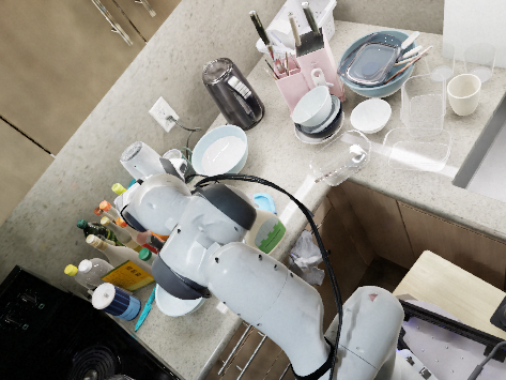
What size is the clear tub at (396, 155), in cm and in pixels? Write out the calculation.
Real size ≈ 19.9 cm
Edge pixels: (381, 146), (450, 151)
Apparent size = √((450 − 381)² + (151 − 146)²) = 69 px
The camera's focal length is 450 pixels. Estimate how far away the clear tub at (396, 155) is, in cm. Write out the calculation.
Distance from the camera = focal length × real size ÷ apparent size = 450 × 19.9 ÷ 69 = 129.8 cm
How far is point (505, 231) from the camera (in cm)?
115.7
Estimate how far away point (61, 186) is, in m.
1.406
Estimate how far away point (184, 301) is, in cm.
144.3
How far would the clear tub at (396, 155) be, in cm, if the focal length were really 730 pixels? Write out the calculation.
Distance from the camera = focal length × real size ÷ apparent size = 730 × 19.9 ÷ 69 = 210.5 cm
